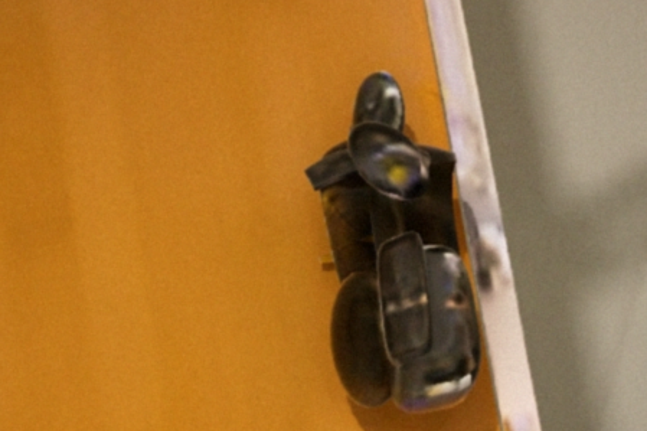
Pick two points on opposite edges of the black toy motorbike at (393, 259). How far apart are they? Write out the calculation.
Real size ~ 10.7 cm
Edge pixels: (367, 75), (416, 413)
Apparent size = sqrt((416 - 367)**2 + (413 - 75)**2) = 342 px
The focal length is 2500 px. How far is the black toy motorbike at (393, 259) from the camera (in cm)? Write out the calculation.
Depth = focal length * real size / apparent size = 2500 * 10.7 / 342 = 78.2 cm
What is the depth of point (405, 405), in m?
0.740
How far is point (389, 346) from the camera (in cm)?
72.5
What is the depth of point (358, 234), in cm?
77.0
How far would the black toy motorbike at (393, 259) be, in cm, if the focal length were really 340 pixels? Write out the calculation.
Depth = focal length * real size / apparent size = 340 * 10.7 / 342 = 10.6 cm
